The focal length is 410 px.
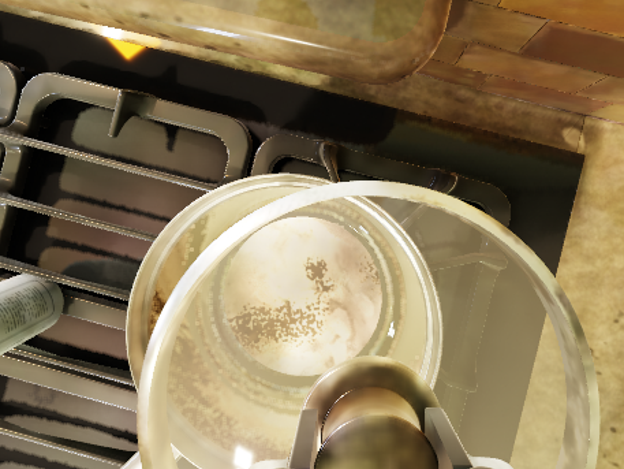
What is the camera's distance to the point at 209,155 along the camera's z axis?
0.385m

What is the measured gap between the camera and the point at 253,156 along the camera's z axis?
380 millimetres

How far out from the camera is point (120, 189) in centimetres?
39.7

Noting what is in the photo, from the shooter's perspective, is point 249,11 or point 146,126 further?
point 146,126

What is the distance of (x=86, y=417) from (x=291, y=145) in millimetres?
319

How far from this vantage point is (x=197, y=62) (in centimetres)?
37.7

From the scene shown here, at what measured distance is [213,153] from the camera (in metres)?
0.384

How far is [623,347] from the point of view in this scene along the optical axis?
364mm

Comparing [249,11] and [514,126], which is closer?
[249,11]

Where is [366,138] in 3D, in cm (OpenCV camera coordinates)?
(5.2, -9.1, 36.7)

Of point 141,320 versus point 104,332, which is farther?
point 104,332

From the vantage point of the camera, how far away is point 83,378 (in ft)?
1.287

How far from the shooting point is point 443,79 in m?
0.357

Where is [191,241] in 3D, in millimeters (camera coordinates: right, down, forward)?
(-77, 2, 276)

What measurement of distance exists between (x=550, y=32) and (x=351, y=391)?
23.4 cm

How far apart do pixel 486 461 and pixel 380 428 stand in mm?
32

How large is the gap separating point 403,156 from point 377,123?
0.039m
